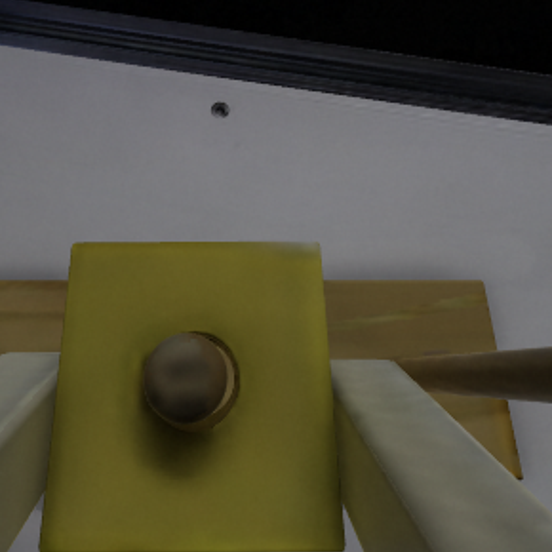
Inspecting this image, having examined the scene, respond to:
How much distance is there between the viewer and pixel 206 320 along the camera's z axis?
95 millimetres

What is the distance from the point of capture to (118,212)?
270 mm

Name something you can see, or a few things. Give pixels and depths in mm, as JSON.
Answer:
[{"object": "yellow block", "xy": [242, 294], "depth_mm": 97}]

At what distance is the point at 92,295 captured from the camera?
0.307 ft

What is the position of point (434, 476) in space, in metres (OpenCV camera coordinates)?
(0.018, 0.022, 0.069)

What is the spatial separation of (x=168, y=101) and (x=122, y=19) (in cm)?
7.7

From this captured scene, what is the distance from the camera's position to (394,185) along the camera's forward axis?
29.2 cm

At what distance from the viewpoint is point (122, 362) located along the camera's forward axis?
0.303 ft

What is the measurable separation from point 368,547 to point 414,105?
0.283 metres

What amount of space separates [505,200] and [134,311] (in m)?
0.263

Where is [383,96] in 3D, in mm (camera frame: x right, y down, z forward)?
(67, -118, 309)

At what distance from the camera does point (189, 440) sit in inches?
3.63

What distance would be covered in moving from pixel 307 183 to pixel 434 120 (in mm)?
91

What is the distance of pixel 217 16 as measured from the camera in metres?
0.417

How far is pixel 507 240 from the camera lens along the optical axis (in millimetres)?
294
